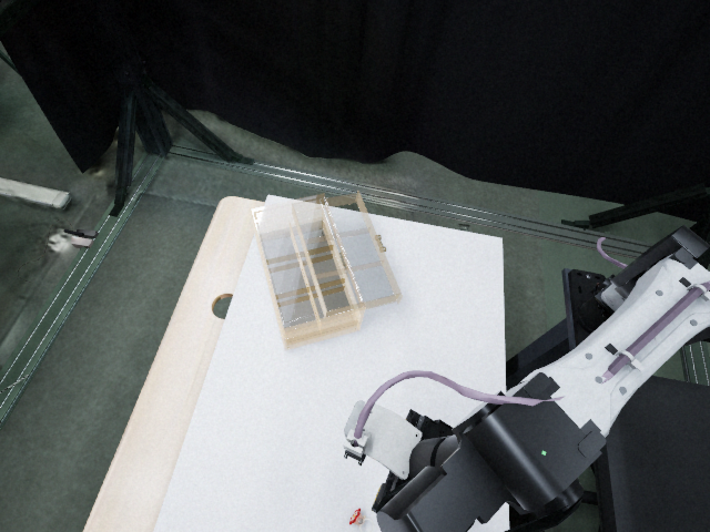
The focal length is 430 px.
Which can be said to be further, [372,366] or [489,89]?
[489,89]

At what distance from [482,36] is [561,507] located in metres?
1.412

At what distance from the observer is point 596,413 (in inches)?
12.28

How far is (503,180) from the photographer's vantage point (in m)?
1.743

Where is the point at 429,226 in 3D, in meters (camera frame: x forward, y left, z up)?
(0.874, -0.154, 0.081)

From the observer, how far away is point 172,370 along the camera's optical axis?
0.703 meters

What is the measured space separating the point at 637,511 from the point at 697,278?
0.706 m

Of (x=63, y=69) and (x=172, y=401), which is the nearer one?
(x=172, y=401)

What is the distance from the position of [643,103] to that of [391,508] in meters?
1.601

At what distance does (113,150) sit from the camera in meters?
1.684

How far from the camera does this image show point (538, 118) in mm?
1486

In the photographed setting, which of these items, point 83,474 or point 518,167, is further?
point 518,167

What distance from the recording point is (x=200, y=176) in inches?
65.25

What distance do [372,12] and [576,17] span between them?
59.0cm

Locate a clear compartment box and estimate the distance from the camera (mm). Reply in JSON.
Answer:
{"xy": [341, 273], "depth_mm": 682}

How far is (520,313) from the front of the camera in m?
1.490

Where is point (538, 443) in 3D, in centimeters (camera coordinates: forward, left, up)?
(30.5, -13.1, -12.7)

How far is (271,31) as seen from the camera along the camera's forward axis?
52.98 inches
